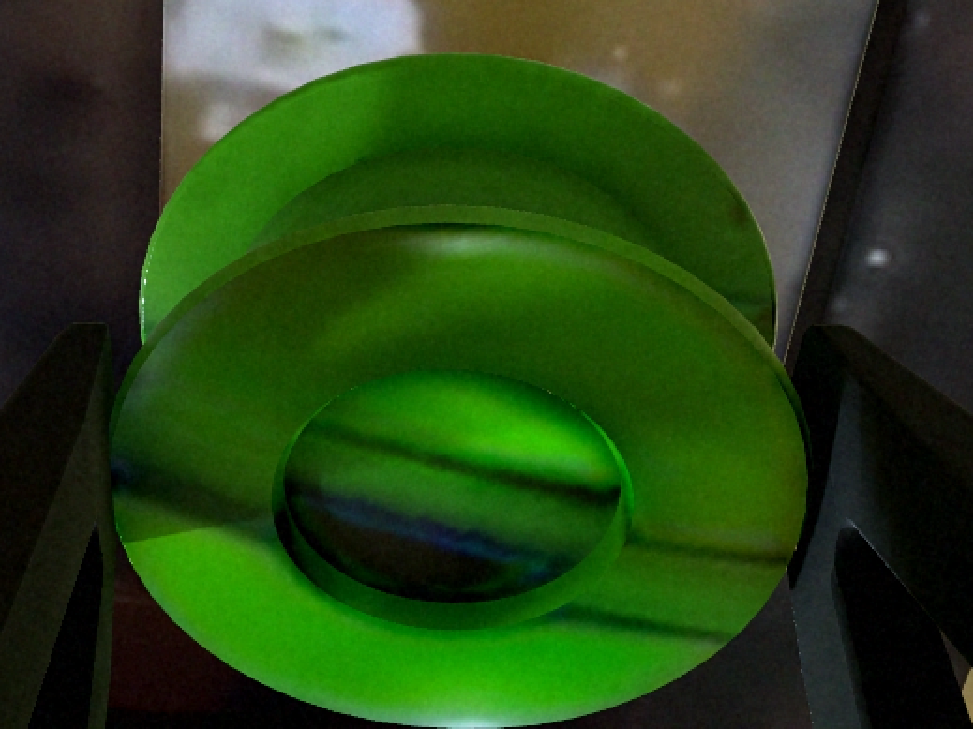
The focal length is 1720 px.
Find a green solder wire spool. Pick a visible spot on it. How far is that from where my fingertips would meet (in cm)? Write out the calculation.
Where the fingertips would meet: at (450, 386), depth ≈ 12.8 cm
Green solder wire spool: at (497, 520), depth ≈ 12.7 cm
Forward = object depth − fingertip depth = 12.7 − 12.8 = -0.1 cm
Right of the fingertips ≈ 0.3 cm
Down from the fingertips ≈ 1.0 cm
Total distance = √(forward² + right² + down²) = √((-0.1)² + 0.3² + 1.0²) = 1.0 cm
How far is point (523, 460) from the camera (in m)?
0.12
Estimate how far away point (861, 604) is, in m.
0.12
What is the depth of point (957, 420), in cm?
10.6
